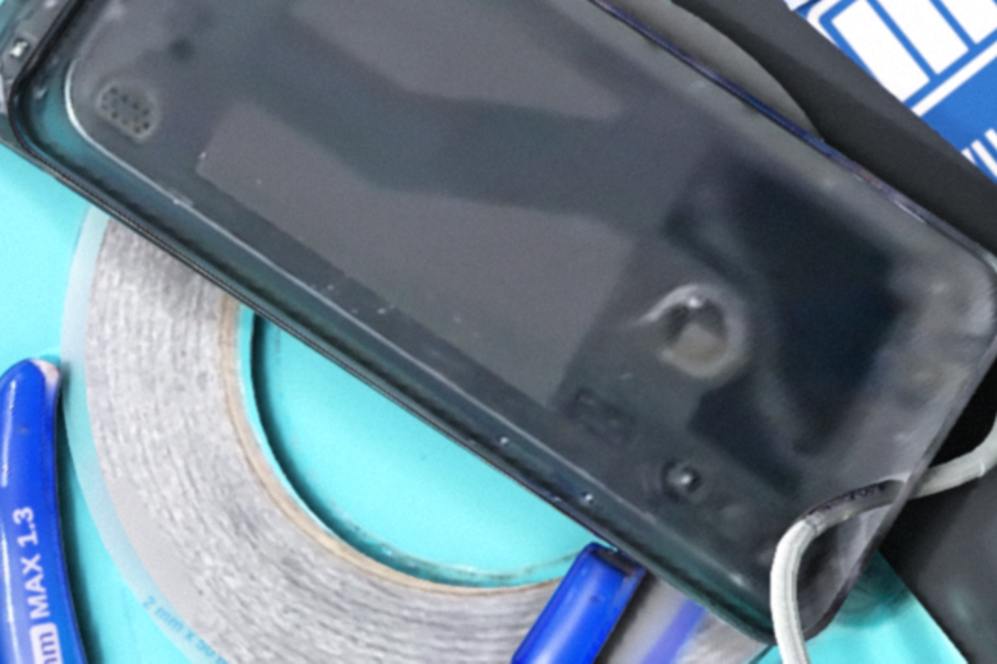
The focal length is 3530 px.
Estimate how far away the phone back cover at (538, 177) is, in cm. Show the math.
Physical span ≈ 7.3 cm
Edge pixels: (391, 397), (641, 23)
Span in the image = √((641 - 391)² + (397 - 23)²) = 450 px
Distance = focal length · physical span / span in the image = 3530 · 7.3 / 450 = 57.3 cm
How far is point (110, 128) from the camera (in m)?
0.574
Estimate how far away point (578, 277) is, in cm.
56.8
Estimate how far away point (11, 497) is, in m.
0.583
